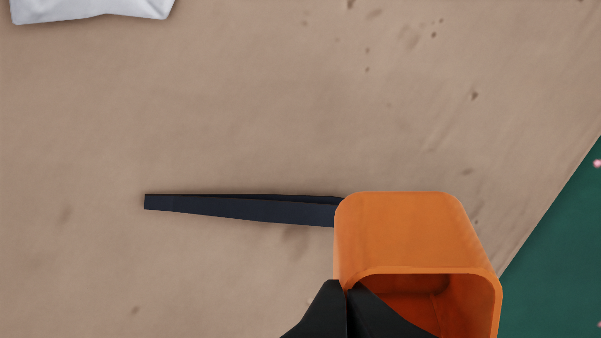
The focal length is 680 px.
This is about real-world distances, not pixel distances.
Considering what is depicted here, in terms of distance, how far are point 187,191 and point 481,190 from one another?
11.8 centimetres

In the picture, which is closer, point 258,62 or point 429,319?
point 429,319

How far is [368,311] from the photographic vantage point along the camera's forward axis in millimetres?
115

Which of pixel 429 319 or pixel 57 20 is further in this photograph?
pixel 57 20

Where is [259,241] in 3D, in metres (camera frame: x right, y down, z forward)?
(-0.016, 0.028, 0.260)

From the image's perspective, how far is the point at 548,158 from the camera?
0.28 m

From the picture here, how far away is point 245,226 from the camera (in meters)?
0.26

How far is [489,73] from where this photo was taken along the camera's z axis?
258 mm

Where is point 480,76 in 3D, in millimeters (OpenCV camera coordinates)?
(68, -35, 258)

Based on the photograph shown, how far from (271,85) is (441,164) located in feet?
0.25

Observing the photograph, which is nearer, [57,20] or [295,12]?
[57,20]

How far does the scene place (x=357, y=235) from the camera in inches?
5.65

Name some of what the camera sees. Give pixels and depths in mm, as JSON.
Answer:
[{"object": "dark tweezers", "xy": [274, 210], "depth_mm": 248}]

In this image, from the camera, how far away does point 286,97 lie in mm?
242

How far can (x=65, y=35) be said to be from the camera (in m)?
0.22

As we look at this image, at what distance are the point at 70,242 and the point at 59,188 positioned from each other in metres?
0.02

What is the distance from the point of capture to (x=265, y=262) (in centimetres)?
26.4

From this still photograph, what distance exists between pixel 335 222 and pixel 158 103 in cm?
9.7
